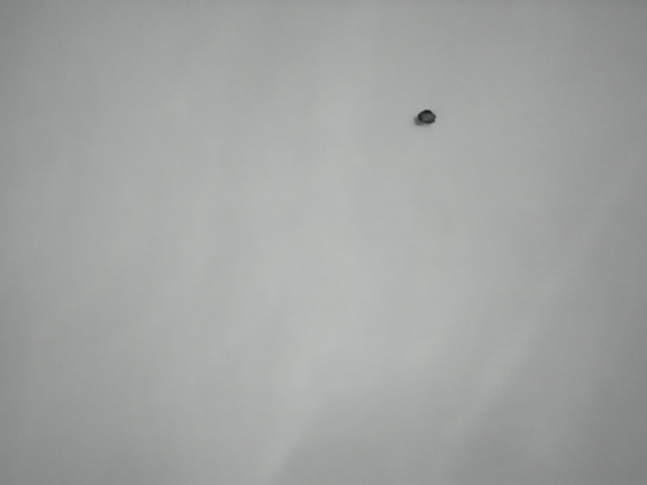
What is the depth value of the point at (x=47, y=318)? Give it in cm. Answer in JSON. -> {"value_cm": 23.8}
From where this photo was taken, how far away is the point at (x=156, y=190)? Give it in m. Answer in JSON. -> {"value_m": 0.254}
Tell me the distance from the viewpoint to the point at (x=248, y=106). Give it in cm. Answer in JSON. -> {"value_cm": 26.6}
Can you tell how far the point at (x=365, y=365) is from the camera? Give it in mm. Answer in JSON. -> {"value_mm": 234}
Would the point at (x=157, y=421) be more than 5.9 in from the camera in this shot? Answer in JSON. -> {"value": true}
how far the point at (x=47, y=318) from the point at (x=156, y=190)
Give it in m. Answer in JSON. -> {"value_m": 0.041}
